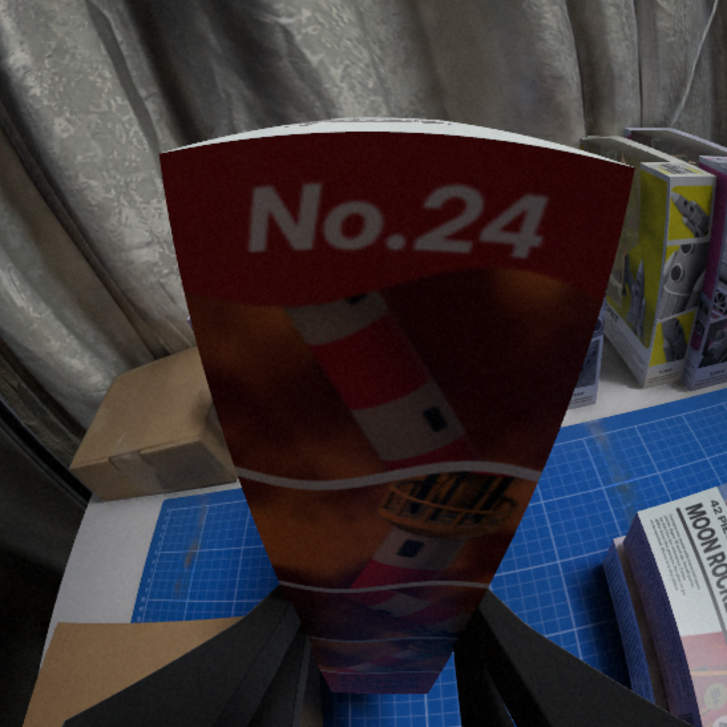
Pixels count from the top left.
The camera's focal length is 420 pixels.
Operator: Do we move right or left to line up with the magenta figure box located at (725, 287)?
Robot: Right.
Operator: How far must the jaws travel forward to reach the level of the magenta figure box located at (725, 287)?
Robot: 180 mm.
Operator: wrist cam: the magenta figure box located at (725, 287) above or below the jaws' center line, how far
Robot: 84 mm up.
